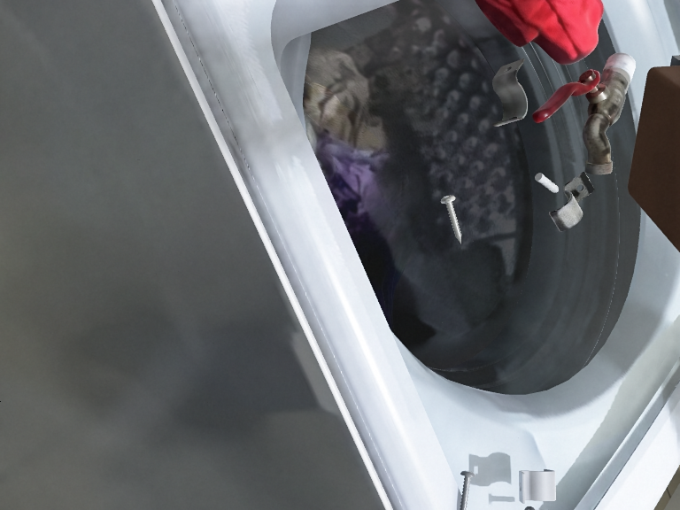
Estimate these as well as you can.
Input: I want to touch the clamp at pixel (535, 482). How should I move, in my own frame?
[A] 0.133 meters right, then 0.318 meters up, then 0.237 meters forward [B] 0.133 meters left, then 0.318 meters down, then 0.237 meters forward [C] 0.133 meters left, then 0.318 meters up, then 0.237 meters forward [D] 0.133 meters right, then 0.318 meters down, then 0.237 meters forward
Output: [D] 0.133 meters right, then 0.318 meters down, then 0.237 meters forward
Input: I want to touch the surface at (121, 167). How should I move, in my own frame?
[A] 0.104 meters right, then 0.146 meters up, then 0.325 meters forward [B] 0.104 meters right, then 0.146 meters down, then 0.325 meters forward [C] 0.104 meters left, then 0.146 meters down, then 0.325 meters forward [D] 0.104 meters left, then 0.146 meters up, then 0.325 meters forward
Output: [C] 0.104 meters left, then 0.146 meters down, then 0.325 meters forward
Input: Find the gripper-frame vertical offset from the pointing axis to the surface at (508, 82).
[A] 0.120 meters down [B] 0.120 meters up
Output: [A] 0.120 meters down
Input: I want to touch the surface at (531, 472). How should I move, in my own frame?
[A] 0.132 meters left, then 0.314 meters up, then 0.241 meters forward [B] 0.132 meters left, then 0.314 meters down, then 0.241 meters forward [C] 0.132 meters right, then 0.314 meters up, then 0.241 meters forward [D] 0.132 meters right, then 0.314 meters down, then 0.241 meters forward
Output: [D] 0.132 meters right, then 0.314 meters down, then 0.241 meters forward
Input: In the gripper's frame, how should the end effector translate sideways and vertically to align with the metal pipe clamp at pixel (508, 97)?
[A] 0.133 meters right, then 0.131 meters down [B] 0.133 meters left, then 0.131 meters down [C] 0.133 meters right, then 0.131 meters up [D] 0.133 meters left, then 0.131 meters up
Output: [A] 0.133 meters right, then 0.131 meters down
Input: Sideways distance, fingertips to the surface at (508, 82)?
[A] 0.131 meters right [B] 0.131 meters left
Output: [A] 0.131 meters right
